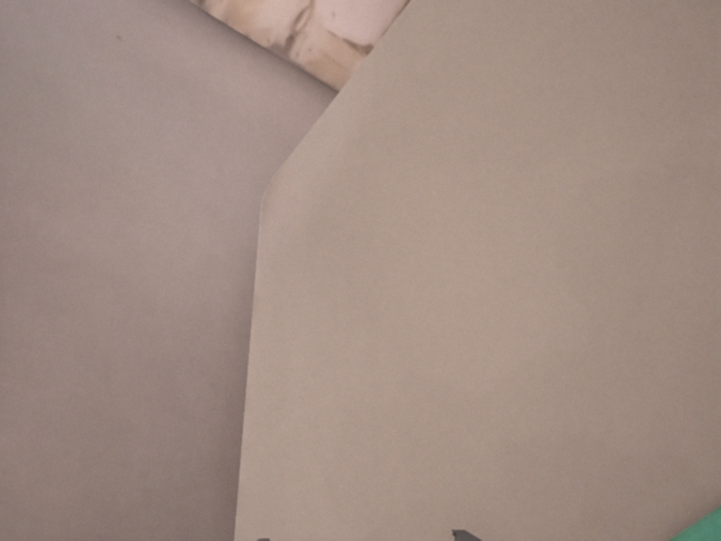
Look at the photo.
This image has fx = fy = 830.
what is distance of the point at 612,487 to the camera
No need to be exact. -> 14 centimeters
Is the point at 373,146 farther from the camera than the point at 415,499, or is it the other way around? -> the point at 373,146
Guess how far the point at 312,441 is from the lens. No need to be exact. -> 24 centimeters
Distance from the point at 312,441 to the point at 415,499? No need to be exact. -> 6 centimeters
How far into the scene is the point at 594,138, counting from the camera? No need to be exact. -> 20 centimeters
